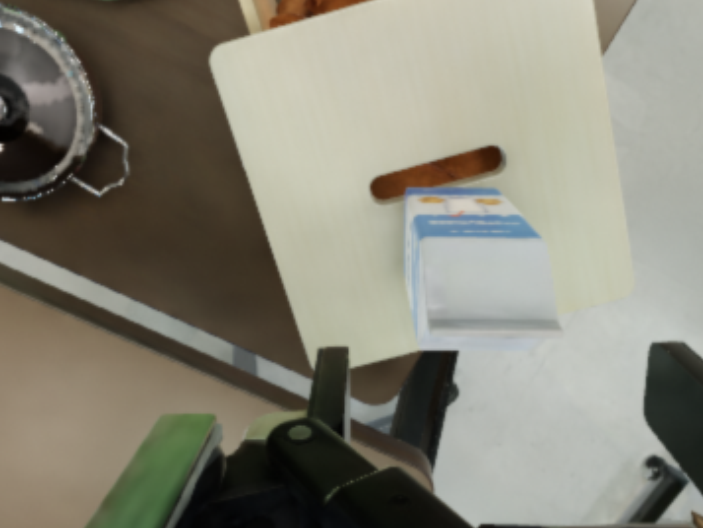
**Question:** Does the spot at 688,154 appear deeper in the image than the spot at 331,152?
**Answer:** yes

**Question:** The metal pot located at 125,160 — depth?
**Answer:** about 36.2 cm

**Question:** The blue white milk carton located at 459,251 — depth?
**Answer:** about 20.1 cm

